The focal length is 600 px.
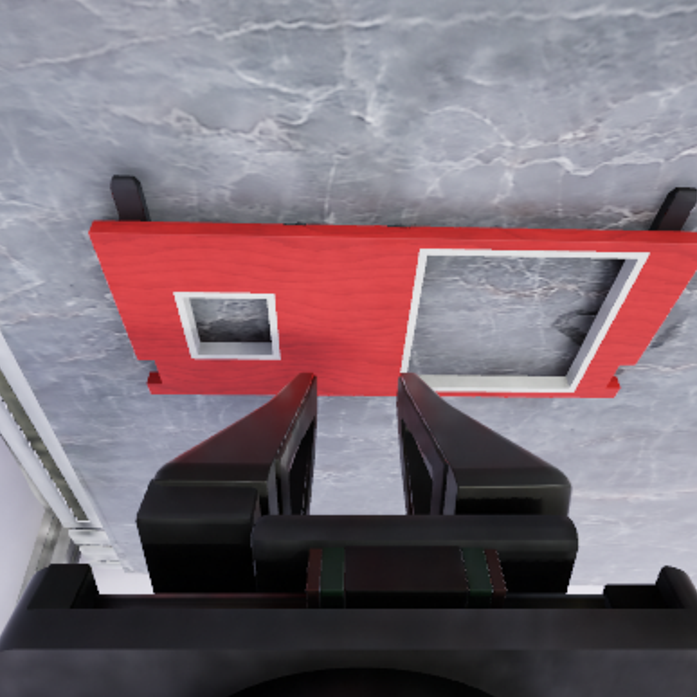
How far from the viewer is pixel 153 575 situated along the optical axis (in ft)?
0.346

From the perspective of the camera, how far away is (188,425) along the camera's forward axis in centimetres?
28.4

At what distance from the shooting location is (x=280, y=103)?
155mm

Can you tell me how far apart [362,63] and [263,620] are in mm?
126

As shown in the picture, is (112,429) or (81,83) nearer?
(81,83)

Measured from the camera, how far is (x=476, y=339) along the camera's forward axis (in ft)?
0.765

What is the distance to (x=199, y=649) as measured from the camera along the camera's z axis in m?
0.081

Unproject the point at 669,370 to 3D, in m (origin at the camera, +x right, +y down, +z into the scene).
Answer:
(0.134, 0.009, 0.249)

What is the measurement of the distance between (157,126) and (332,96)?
0.049 meters

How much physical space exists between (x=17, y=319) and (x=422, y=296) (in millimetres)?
151

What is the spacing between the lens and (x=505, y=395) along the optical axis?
24.5 centimetres

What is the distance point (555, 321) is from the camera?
225 millimetres

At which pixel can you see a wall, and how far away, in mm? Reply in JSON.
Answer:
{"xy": [330, 334], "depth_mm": 213}

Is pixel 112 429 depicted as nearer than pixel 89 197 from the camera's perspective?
No

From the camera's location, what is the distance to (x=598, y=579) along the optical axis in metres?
0.456

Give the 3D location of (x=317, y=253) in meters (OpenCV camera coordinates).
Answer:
(-0.009, -0.030, 0.183)

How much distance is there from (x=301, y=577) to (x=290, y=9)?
0.122 m

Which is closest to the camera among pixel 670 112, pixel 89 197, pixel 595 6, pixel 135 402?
pixel 595 6
